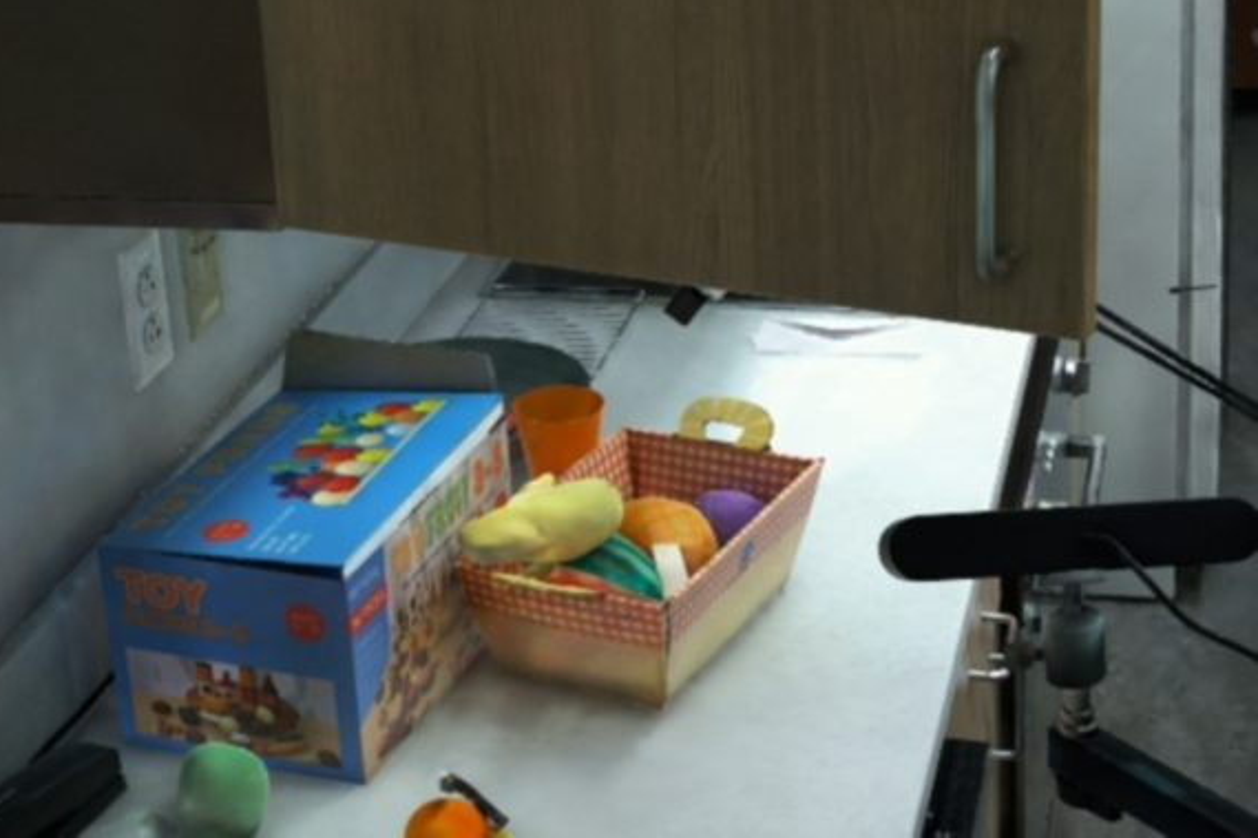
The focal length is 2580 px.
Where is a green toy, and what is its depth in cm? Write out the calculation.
Position in the image: (228, 774)
Edge pixels: (177, 790), (266, 790)
Size in the image = 266 - 177 = 89 px
Actual size ≈ 6.1 cm
Distance from the camera = focal length × actual size / size in the image = 2580 × 6.1 / 89 = 176.8 cm
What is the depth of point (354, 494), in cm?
185.5
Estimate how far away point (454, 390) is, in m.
2.011
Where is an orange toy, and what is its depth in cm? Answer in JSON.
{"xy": [474, 819], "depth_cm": 170.0}
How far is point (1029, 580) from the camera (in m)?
2.543
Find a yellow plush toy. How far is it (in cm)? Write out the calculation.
Position in the image: (553, 531)
Edge pixels: (485, 563), (612, 483)
Size in the image = √((612 - 485)² + (563 - 483)²) = 150 px
Actual size ≈ 11.4 cm
Distance from the camera = focal length × actual size / size in the image = 2580 × 11.4 / 150 = 196.1 cm
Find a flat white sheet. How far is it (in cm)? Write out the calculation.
Position in the image: (856, 330)
Edge pixels: (749, 337), (925, 337)
Size in the image = 925 - 749 = 176 px
Actual size ≈ 17.1 cm
Distance from the camera = focal length × actual size / size in the image = 2580 × 17.1 / 176 = 250.7 cm
